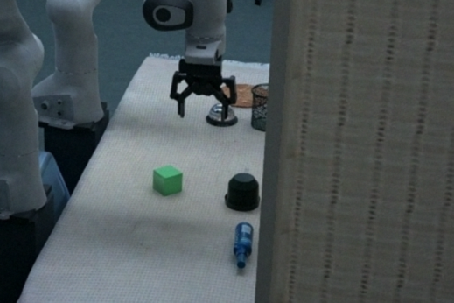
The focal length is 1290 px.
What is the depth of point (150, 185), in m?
3.103
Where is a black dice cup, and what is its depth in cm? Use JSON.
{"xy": [243, 182], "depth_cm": 297.7}
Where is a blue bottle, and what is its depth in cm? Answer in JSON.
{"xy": [246, 238], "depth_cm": 279.7}
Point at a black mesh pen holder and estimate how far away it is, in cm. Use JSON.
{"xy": [259, 122], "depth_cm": 338.9}
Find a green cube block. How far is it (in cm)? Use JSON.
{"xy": [166, 186], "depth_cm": 304.2}
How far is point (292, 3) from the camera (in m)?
2.199
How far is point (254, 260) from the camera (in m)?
2.791
